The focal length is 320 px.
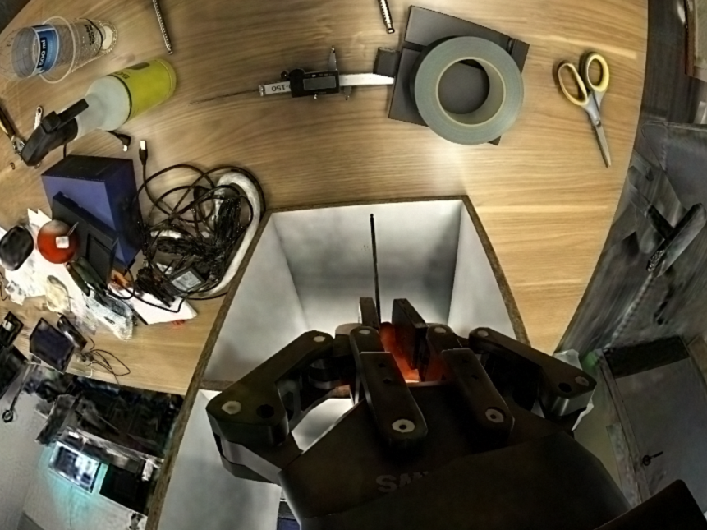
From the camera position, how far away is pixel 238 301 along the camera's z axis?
35.8 cm

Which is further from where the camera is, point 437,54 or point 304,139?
point 304,139

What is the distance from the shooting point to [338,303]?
61.0cm

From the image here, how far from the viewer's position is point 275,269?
1.610ft

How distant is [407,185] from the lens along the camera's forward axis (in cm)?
46.3

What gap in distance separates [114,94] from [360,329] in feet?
1.173

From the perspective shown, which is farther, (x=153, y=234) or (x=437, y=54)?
(x=153, y=234)

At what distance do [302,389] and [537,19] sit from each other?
475mm

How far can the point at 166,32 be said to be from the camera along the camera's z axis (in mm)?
306

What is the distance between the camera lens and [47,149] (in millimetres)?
193

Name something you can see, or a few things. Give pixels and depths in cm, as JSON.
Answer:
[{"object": "grey-green tape roll", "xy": [507, 101], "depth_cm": 30.4}, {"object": "clear plastic bottle", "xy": [45, 52], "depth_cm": 18.8}, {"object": "spray bottle", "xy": [114, 94], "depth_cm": 25.0}]

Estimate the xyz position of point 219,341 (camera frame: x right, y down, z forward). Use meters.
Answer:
(-0.137, 0.078, 0.307)

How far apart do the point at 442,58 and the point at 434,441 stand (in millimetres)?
341

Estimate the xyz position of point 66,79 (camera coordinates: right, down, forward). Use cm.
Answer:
(-48.3, -31.9, 32.9)

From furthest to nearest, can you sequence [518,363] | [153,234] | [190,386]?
[153,234]
[190,386]
[518,363]

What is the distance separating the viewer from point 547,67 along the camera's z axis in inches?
12.83

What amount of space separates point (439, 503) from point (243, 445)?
59mm

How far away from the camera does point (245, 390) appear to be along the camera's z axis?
0.087 m
